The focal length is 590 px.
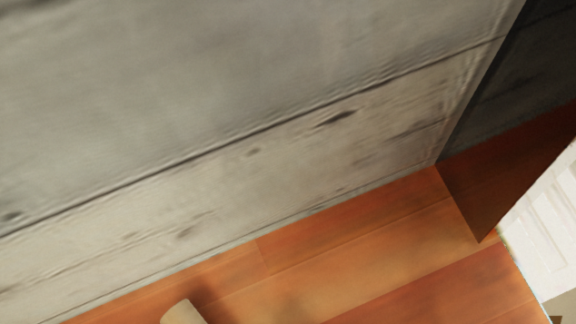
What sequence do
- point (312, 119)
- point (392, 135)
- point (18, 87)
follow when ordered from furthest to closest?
point (392, 135) → point (312, 119) → point (18, 87)

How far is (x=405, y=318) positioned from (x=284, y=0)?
19.2 cm

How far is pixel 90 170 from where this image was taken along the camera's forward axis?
0.157m

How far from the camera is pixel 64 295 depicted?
24.3 centimetres

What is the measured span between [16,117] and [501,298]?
0.231 m

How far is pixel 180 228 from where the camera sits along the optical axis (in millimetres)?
229

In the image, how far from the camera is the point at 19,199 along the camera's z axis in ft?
0.507

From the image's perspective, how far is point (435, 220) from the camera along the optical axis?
290mm

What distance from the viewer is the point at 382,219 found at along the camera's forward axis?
0.954ft

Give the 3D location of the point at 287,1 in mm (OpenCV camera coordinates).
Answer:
(0, -34, 125)

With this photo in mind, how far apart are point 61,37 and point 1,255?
10.2cm

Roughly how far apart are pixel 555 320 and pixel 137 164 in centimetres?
29.9

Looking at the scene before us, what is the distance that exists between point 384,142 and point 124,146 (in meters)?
0.117

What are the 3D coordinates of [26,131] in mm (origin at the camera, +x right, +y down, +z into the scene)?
(-57, -7, 129)

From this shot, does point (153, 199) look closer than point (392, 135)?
Yes

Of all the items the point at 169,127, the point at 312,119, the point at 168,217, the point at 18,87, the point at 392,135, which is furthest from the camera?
the point at 392,135

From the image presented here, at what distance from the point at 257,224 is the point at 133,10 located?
6.73 inches

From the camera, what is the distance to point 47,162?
0.472 feet

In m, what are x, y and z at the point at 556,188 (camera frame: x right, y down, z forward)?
(0.135, 0.013, 0.294)

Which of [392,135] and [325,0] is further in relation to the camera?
[392,135]

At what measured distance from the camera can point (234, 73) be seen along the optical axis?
0.143 m

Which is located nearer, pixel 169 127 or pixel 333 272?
pixel 169 127

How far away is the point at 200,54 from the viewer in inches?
5.11
